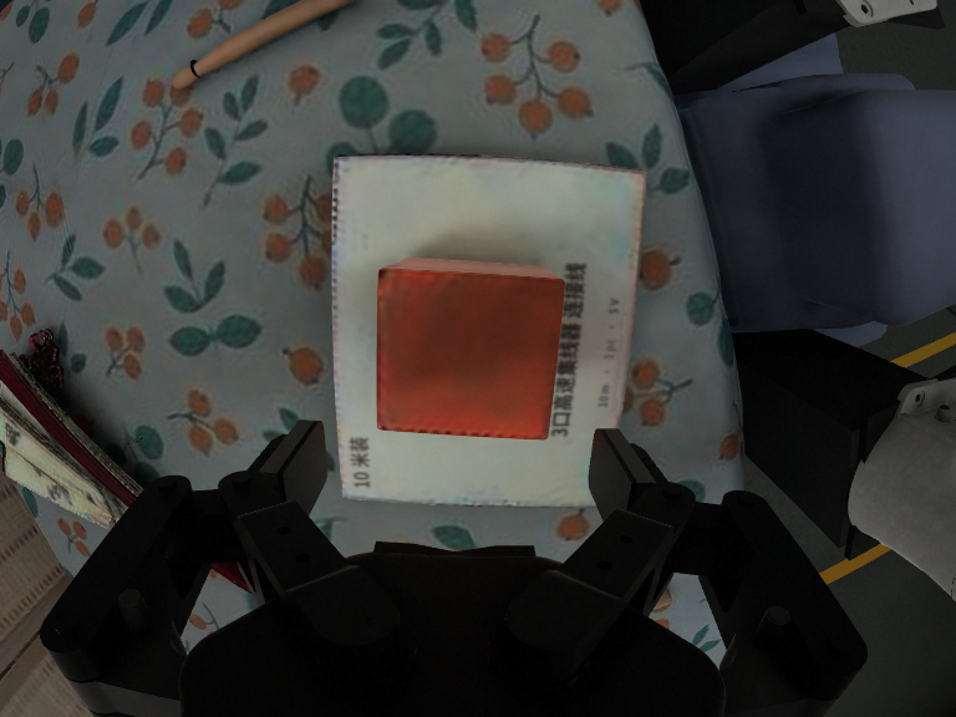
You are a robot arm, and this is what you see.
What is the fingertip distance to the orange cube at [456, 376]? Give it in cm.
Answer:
It's 4.4 cm.
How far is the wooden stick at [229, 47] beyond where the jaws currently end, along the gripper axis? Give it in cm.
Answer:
About 14.4 cm, forward only.
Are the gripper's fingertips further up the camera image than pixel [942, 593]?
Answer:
Yes.
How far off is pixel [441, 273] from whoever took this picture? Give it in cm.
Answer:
The camera is 18.2 cm from pixel [441, 273].
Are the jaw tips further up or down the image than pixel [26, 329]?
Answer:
In the image, the jaw tips appear further down.
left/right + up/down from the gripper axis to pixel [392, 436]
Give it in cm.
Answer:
The sideways and vertical offset from the gripper's axis to pixel [392, 436] is 4.0 cm left and 4.8 cm down.
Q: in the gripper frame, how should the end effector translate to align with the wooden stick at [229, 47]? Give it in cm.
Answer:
15.0 cm left and 19.8 cm up, then it's aligned.
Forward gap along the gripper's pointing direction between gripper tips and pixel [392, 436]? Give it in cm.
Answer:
11.0 cm more.
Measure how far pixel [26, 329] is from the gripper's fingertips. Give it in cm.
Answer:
Estimated at 43.6 cm.
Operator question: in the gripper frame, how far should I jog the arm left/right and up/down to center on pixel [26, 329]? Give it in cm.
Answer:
Aligning the claw with pixel [26, 329] in the gripper frame takes 40.3 cm left and 1.3 cm up.
